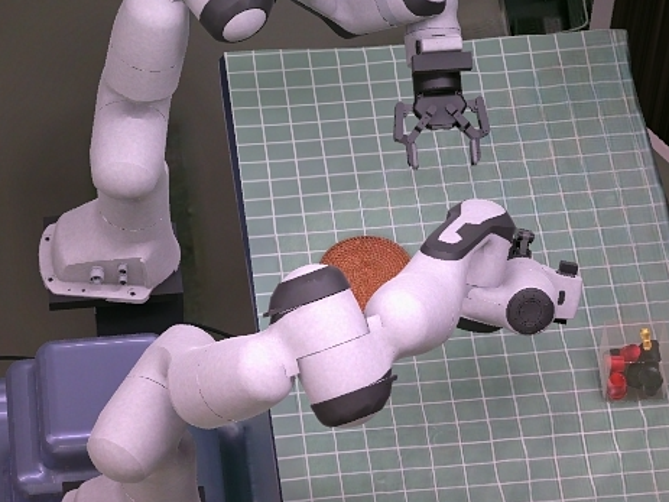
Which sits closer to the camera, pixel 591,210 or pixel 174,32, in this frame?
Pixel 174,32.

the clear box at pixel 639,368 further than 6.2 m from cam
(yes/no)
No.

how far between the clear box at pixel 639,368 and pixel 305,75
No need to be exact.
About 0.8 m.

